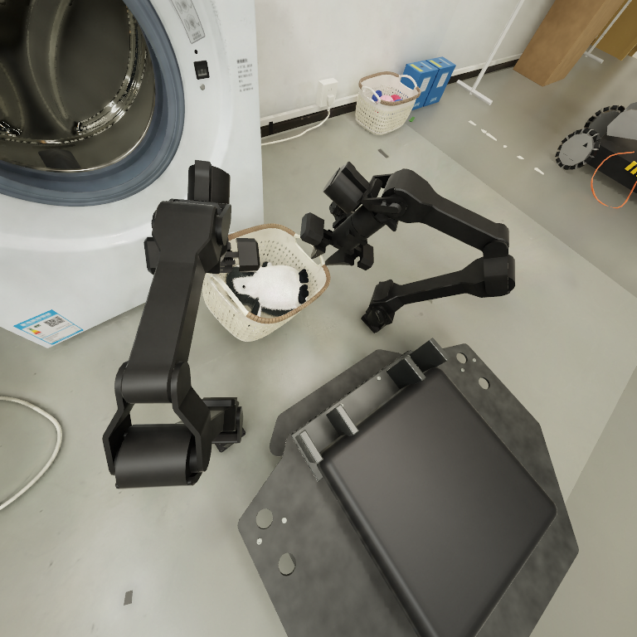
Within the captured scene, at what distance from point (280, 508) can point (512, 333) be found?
2.850ft

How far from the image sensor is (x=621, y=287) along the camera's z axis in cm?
106.6

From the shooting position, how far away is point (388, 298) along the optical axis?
0.653m

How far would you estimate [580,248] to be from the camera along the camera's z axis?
1.141 metres

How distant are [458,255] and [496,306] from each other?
23.4 centimetres

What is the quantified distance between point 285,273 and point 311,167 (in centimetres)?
67.9

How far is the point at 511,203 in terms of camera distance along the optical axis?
3.985 ft

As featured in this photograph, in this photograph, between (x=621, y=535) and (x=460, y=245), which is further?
(x=460, y=245)

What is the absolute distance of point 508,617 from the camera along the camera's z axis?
42.0 centimetres

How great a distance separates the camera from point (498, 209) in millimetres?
1180

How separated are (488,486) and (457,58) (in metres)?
2.245

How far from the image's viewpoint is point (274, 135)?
46.24 inches

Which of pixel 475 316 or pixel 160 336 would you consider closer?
pixel 160 336

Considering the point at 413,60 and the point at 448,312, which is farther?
the point at 413,60

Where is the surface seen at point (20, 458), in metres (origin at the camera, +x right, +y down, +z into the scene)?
(-0.609, 0.286, 0.542)

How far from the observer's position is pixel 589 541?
0.632 meters

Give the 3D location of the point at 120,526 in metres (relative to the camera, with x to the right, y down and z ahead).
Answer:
(-0.387, 0.406, 0.519)
